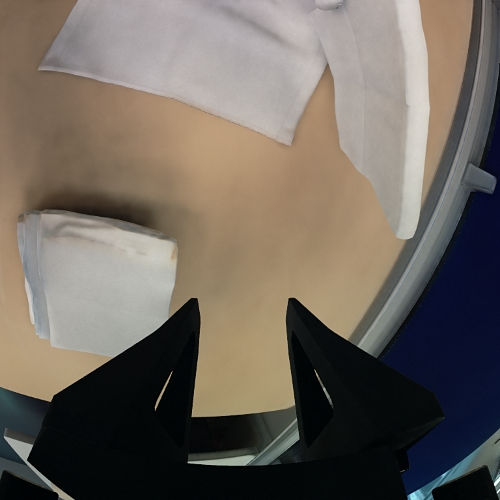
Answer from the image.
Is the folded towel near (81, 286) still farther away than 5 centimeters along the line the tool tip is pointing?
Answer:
Yes.
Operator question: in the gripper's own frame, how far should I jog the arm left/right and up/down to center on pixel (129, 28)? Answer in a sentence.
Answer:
The gripper should go 11.7 centimeters to the left and 19.2 centimeters up.
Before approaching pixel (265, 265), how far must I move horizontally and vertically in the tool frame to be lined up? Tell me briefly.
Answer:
Move 3.1 centimeters to the right and 11.6 centimeters down.
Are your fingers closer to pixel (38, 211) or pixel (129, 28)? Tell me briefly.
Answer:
closer: pixel (38, 211)
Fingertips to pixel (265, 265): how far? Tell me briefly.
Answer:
Approximately 24.3 centimeters.
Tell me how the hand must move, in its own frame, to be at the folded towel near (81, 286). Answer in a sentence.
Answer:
Go 16.4 centimeters to the left, 5.9 centimeters down and 8.7 centimeters forward.
